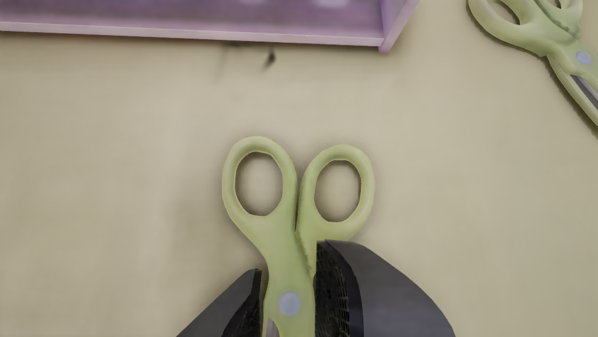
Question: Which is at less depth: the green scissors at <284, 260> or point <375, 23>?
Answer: The green scissors at <284, 260>.

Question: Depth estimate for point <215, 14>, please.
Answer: 10.8 cm.

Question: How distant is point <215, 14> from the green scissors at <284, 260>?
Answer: 11.7 cm.

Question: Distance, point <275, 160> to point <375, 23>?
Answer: 8.7 cm.

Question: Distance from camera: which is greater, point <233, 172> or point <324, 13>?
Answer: Point <324, 13>.

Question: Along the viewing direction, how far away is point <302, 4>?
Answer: 11.2 cm.

